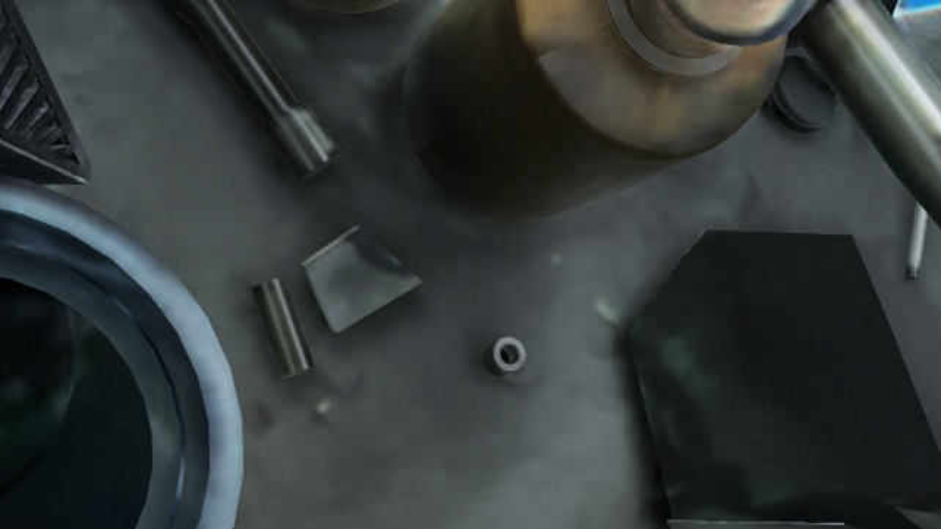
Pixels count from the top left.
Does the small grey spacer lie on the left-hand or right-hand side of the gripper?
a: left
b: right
b
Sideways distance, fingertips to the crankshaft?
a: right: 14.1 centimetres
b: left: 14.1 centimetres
a
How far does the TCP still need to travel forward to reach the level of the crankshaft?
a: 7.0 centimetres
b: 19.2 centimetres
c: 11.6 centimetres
c
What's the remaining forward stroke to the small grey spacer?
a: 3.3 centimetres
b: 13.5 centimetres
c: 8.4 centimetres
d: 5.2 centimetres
b
